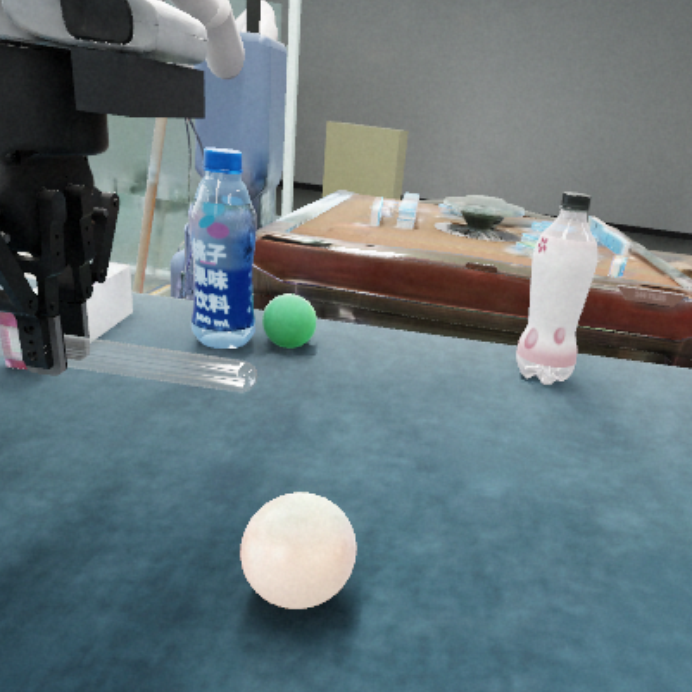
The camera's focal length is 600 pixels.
The range from the camera to the blue drink bottle at pixel (228, 237) is 644 millimeters.
Going straight from the green ball at pixel (287, 314) to the empty glass test tube at pixel (188, 370) covers 316 millimeters.
Measured from the camera, the farther of the empty glass test tube at pixel (188, 370) and point (370, 363) is point (370, 363).
The camera is separated from the green ball at pixel (287, 314) by 678 millimeters.
The vector from the blue drink bottle at pixel (228, 237) to point (370, 363) has a length of 203 millimeters.
In this image, the white pink drink bottle at pixel (572, 244) is behind point (263, 561) by roughly 303 millimeters.
The distance from the camera to point (637, 278) exceeds that to point (163, 635) by 974 millimeters.
